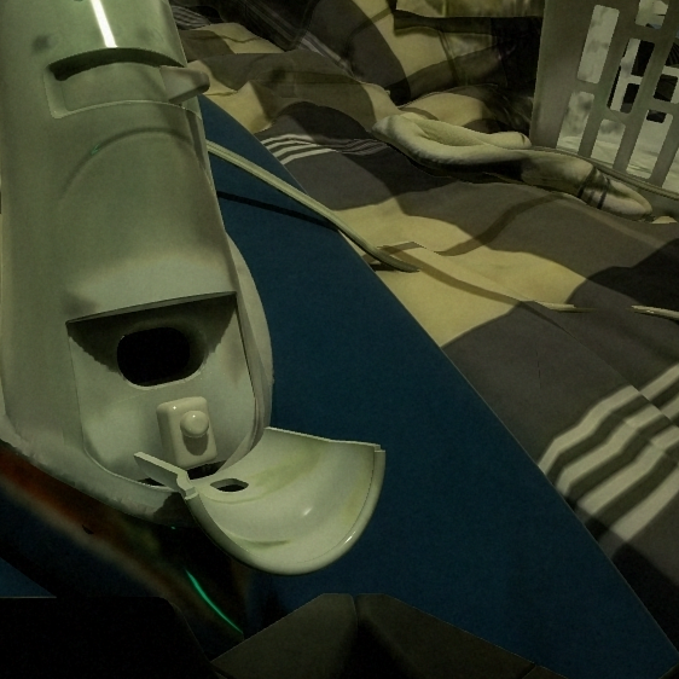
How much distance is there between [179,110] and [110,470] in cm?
6.7

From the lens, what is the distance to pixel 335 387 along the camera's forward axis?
0.662ft

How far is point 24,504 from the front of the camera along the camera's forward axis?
0.404 ft

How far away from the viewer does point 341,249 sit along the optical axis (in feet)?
0.958

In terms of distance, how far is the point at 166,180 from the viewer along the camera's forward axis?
0.114 metres

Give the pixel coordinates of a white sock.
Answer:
[568,172]

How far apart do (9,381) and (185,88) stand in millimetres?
66

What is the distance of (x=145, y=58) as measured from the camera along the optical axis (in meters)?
0.115

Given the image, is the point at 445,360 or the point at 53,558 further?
the point at 445,360

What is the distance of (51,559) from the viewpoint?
123 millimetres

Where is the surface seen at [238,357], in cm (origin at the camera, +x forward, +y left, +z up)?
(13.1, 2.1, -0.4)

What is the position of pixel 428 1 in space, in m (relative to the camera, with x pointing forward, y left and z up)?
(0.735, -0.102, 0.388)

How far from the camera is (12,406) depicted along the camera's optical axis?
124 millimetres

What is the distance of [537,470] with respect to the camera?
0.626 feet

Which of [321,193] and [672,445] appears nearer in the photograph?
[672,445]

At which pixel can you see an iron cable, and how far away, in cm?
[302,199], 30.5 cm

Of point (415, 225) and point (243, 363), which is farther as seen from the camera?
point (415, 225)

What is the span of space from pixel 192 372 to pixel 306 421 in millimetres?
64

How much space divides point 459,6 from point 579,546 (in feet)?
2.414
